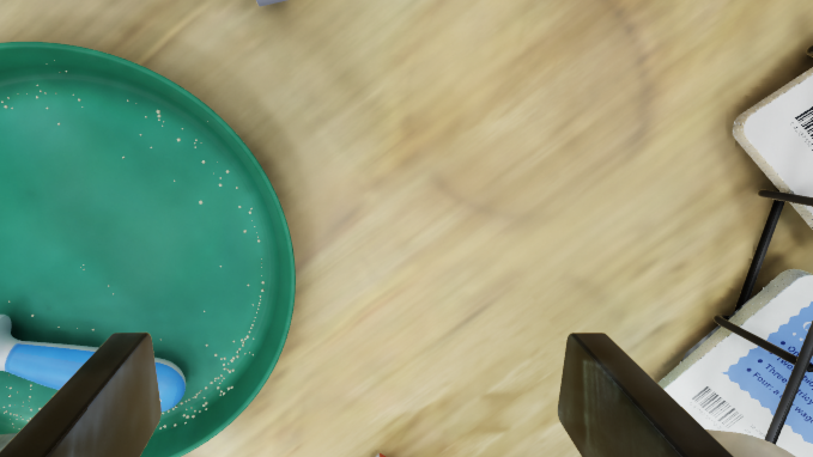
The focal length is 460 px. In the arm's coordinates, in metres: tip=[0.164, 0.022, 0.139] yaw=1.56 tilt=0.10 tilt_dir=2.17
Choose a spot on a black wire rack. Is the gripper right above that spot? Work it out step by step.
Black wire rack: at (772, 432)
Spot straight below the gripper: (336, 229)
Offset right in the image ≈ 0.184 m
Offset up in the image ≈ -0.079 m
Image right, in the arm's axes = (cos(yaw), sin(yaw)) = (cos(1.56), sin(1.56)) = (0.011, 1.000)
Image up, in the arm's axes = (-sin(yaw), cos(yaw)) = (-1.000, 0.011)
Move = offset right × image right + offset up × image up = 0.184 × (0.011, 1.000) + (-0.079) × (-1.000, 0.011) = (0.081, 0.183) m
Goal = tip + move = (0.164, 0.022) + (0.081, 0.183) = (0.245, 0.205) m
Length of the move = √(0.081² + 0.183²) = 0.200 m
Lined up (within 0.02 m)? 0.200 ≥ 0.02, so no
